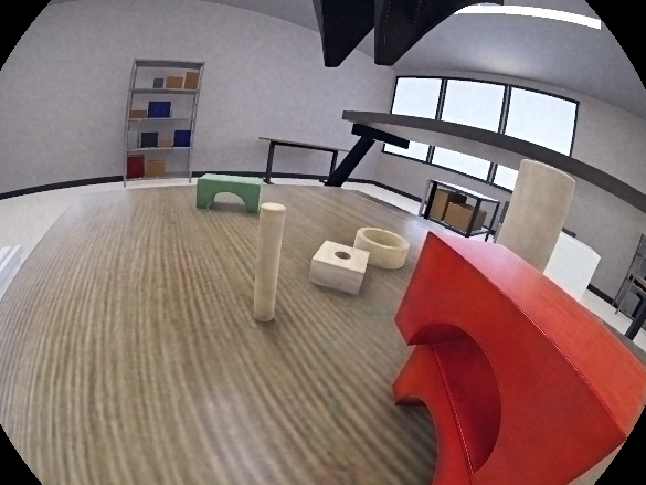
Q1. Where along the depth axis is the red arch located at (462,285), counting from the camera?
A1. About 4.3 cm from the camera.

Q2. distance camera the point at (433,242)
A2. About 5.5 cm from the camera.

Q3. The tall cylinder located at (550,202) or the green arch located at (251,193), which one's closer?
A3. Closer: the tall cylinder

